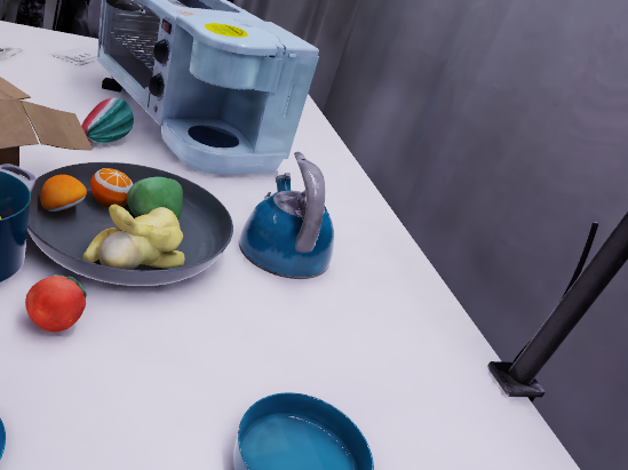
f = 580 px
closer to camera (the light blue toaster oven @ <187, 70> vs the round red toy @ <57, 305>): The round red toy.
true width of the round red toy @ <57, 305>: 5.6 centimetres.
